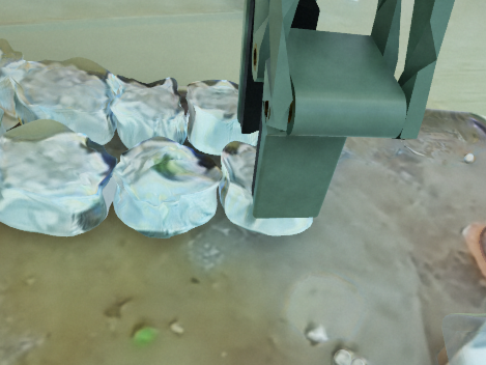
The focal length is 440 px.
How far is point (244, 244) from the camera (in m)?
0.17
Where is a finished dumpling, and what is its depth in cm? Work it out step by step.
Location: (155, 110)
Opposite edges: (112, 112), (182, 107)
Apparent size = √((182 − 112)² + (112 − 107)²) = 70 px
Actual size ≈ 3.0 cm
Distance = focal length × actual size / apparent size = 440 × 3.0 / 70 = 18.9 cm
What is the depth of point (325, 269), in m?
0.17
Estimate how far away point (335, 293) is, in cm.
16.5
